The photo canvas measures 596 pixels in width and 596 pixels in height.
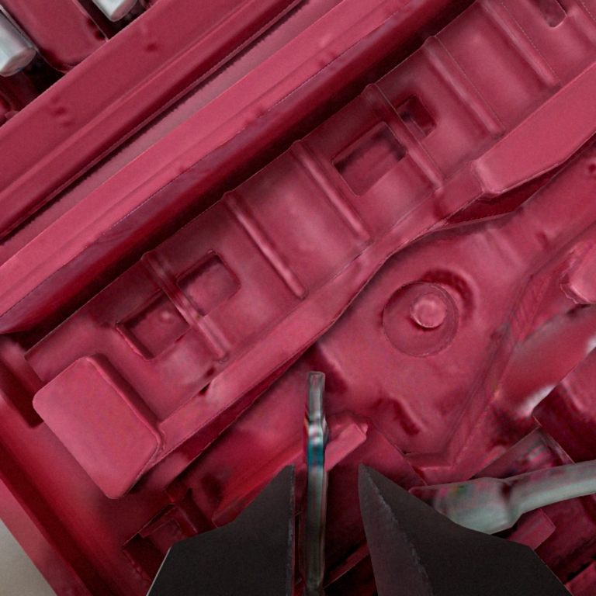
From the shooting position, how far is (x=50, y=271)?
0.073 m

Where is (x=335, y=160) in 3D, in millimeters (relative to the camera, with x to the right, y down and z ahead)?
(8, -29, 85)

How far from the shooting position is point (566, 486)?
75mm

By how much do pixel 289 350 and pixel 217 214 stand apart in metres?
0.031

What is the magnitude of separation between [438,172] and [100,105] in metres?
0.066

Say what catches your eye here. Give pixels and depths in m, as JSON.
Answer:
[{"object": "slim metal rod", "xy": [312, 520], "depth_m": 0.076}]

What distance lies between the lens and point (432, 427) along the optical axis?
8.8cm

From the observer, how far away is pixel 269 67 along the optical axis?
75 mm

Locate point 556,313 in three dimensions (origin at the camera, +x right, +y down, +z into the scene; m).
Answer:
(0.053, 0.003, 0.081)

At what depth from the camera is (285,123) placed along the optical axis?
86 millimetres

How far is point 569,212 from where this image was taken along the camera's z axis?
9.0 centimetres

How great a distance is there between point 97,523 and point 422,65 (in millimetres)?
113

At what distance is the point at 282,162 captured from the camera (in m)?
0.082

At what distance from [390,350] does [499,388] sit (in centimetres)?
2.3

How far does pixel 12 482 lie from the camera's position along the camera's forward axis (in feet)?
0.240
